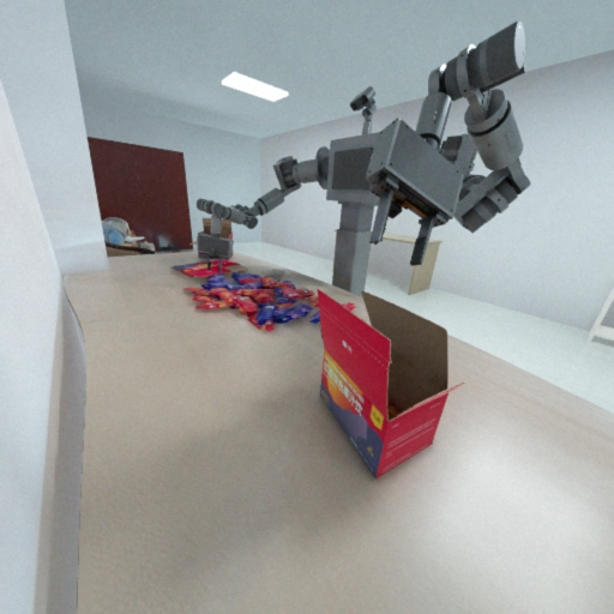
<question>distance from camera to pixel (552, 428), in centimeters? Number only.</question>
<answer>57.7</answer>
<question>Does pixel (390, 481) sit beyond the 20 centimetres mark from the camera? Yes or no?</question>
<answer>Yes.</answer>
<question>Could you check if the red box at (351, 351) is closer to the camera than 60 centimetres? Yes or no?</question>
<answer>Yes.</answer>
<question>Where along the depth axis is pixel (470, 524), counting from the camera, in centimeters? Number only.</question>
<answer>39.2</answer>
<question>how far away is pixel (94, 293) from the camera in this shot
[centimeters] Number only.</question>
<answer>118.4</answer>
